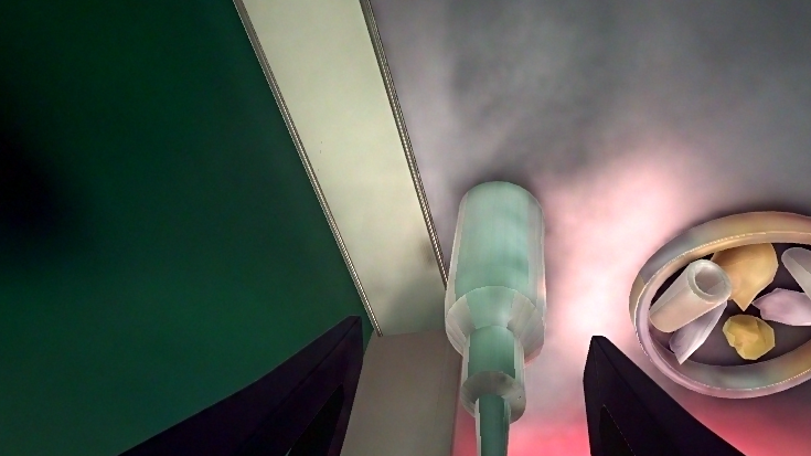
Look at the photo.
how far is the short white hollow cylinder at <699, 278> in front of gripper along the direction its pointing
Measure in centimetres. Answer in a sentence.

The forward offset of the short white hollow cylinder at <699, 278> from the gripper's fingertips along the gripper's pointing direction is 6 cm.

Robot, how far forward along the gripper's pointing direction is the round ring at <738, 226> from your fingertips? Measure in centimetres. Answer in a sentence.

The fingertips would draw even with the round ring at <738, 226> after a forward move of 6 cm.

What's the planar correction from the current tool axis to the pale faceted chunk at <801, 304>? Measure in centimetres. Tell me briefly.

Go 12 cm to the right and 4 cm down.

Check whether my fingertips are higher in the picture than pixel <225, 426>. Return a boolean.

True.

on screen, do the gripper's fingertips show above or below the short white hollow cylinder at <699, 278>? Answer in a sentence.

In the picture, the gripper's fingertips are below the short white hollow cylinder at <699, 278>.

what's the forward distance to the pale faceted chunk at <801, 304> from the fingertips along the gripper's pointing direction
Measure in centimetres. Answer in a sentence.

Projected onto the approach axis, the distance from the fingertips to the pale faceted chunk at <801, 304> comes to 6 cm.

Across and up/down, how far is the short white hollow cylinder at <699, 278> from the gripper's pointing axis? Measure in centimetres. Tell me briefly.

You'd move 8 cm to the right and 2 cm down.

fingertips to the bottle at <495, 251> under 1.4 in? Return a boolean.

True

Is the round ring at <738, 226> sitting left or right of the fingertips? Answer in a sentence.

To reach the round ring at <738, 226>, the hand has to go right.

